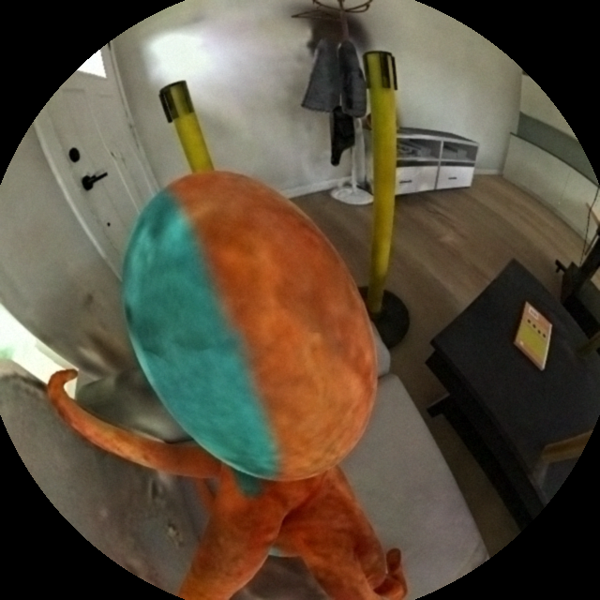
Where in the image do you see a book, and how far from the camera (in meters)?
(533,341), 0.353 meters

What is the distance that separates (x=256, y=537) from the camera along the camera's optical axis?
92 millimetres

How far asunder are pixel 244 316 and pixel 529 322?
29.73 inches

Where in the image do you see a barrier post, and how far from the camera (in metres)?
[184, 106], 0.341 metres

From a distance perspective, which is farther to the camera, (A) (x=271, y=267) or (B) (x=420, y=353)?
(B) (x=420, y=353)

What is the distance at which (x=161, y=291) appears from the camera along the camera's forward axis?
0.216ft

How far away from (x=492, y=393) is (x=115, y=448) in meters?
0.650

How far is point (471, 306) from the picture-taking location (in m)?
0.474

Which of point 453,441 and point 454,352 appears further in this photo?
point 453,441

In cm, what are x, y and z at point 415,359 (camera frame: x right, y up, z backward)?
(48.0, -24.7, -80.9)

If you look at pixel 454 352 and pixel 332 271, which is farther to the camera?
pixel 454 352

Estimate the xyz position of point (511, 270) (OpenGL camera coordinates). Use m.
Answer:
(0.755, 0.105, -0.529)

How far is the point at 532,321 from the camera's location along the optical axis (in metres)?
0.389

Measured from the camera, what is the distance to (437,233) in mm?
1324

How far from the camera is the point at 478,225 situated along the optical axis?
1370 millimetres

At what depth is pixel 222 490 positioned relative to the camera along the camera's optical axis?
133 millimetres

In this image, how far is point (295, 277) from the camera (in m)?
0.077

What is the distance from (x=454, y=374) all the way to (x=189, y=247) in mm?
581

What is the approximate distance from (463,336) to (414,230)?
3.881ft
